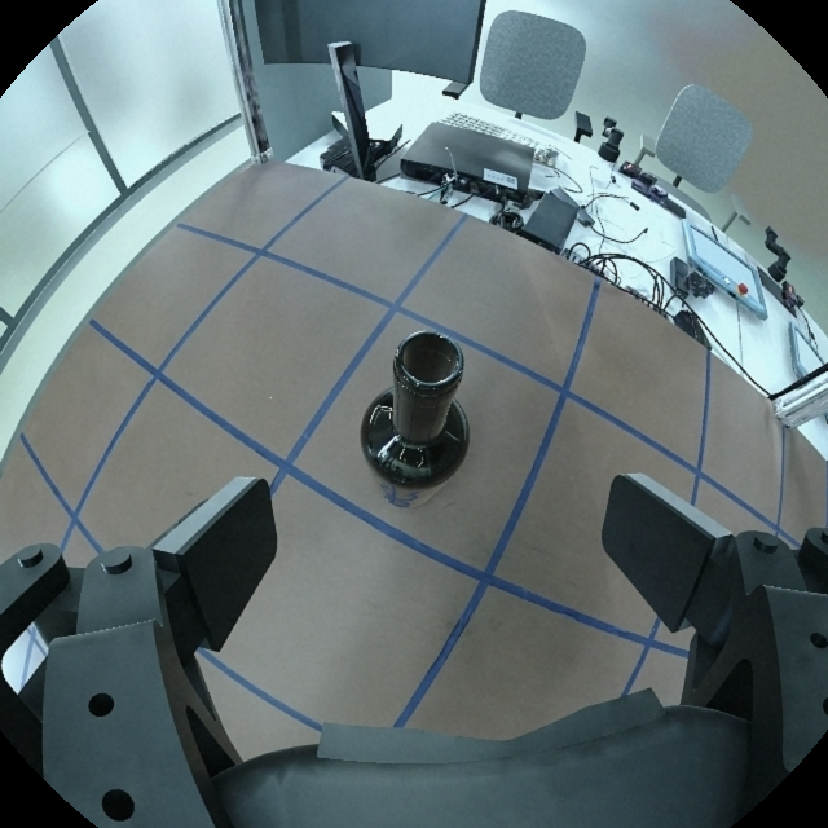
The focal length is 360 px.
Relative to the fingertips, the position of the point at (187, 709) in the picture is lower.
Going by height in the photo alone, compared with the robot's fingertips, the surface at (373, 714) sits lower.
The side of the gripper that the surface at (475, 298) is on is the right.
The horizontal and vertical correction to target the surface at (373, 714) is 5.0 cm left and 31.9 cm down.
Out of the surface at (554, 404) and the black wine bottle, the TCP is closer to the black wine bottle.
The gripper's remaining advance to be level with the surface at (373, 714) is 12.9 cm.
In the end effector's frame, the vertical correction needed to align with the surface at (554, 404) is 3.0 cm down.
